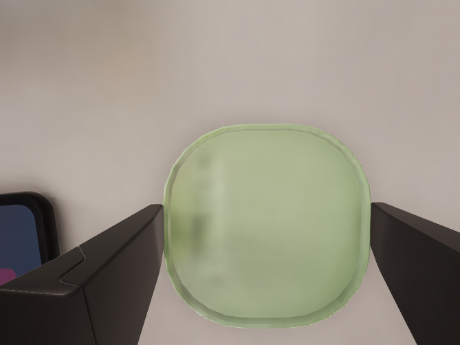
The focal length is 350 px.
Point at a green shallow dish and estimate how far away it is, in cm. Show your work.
Location: (266, 266)
Edge pixels: (164, 226), (370, 226)
Apparent span = 370 - 164 = 206 px
Real span: about 6.7 cm
Depth = focal length * real span / apparent span = 350 * 6.7 / 206 = 11.4 cm
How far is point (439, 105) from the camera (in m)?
0.148
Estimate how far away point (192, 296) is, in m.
0.116
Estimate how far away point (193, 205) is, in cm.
11.3
